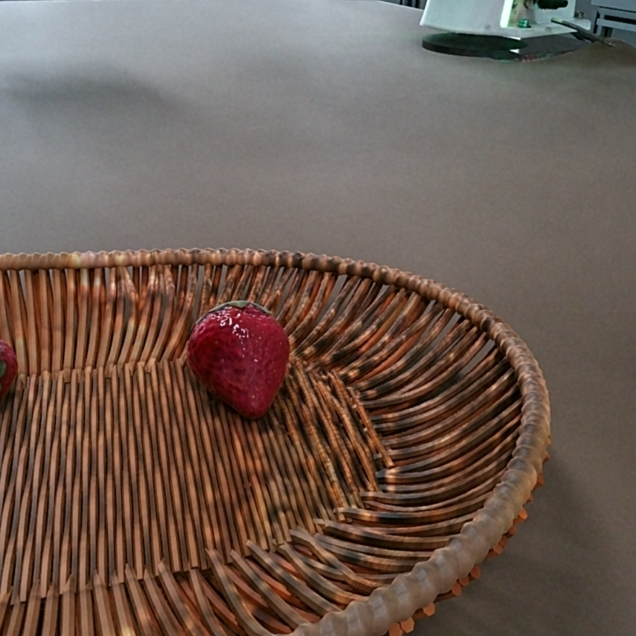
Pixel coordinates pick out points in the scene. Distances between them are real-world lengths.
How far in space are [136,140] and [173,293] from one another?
28.3 centimetres

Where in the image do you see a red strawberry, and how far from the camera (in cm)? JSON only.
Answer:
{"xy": [236, 367], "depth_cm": 21.7}

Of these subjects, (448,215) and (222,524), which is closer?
(222,524)

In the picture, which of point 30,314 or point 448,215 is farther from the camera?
point 448,215

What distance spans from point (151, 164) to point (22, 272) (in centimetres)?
16.7

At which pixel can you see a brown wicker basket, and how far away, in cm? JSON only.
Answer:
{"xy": [133, 502], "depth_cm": 19.3}

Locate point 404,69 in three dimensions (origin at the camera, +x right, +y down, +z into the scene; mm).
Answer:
(97, -279, 793)

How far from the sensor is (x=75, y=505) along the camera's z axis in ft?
0.619

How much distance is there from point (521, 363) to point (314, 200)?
24.2 centimetres

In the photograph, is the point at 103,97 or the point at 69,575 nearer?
the point at 69,575

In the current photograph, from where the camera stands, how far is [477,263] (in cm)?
35.1

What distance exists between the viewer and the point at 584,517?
20.4 centimetres

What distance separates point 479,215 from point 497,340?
0.666ft

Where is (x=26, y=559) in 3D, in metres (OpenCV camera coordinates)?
(-0.071, 0.059, 0.173)

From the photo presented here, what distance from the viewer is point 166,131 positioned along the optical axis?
544mm

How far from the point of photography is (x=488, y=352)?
228mm

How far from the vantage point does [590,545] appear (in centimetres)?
19.5

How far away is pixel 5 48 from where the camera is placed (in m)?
0.840

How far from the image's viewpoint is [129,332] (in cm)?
26.3
